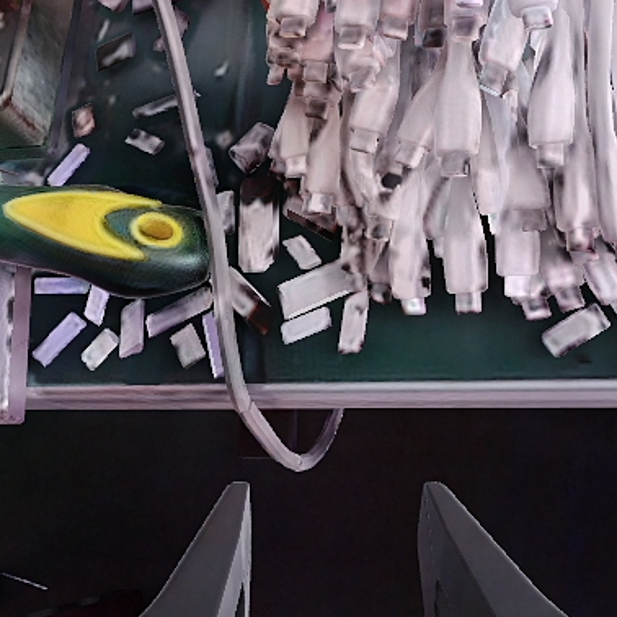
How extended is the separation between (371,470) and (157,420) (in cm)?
32.0

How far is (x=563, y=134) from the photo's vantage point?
0.663 feet

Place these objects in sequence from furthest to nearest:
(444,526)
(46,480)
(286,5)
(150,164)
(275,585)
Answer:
1. (46,480)
2. (275,585)
3. (150,164)
4. (286,5)
5. (444,526)

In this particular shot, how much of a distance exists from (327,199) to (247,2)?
0.11 meters

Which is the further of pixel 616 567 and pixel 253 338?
pixel 616 567

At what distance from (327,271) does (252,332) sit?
0.03m

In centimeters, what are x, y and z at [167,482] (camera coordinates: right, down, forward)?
(-20.0, 24.6, 100.6)

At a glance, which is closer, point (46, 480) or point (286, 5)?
point (286, 5)

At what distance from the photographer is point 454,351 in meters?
0.23

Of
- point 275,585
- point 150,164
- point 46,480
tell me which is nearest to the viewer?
point 150,164

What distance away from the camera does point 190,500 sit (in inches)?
39.05

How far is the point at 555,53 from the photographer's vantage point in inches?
8.22

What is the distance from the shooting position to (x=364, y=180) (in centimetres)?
21.7

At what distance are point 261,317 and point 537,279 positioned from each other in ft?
0.30

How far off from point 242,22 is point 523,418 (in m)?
0.77

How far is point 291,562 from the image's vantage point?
0.94 m

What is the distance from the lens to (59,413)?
1069mm

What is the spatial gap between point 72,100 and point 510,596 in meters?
0.27

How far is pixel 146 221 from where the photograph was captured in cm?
23.8

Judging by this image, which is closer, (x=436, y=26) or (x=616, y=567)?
(x=436, y=26)

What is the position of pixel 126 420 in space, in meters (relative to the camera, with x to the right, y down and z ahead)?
(-0.269, 0.165, 1.045)

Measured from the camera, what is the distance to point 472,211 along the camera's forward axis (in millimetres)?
212

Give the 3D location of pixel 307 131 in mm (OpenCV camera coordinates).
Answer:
(0, -59, 233)
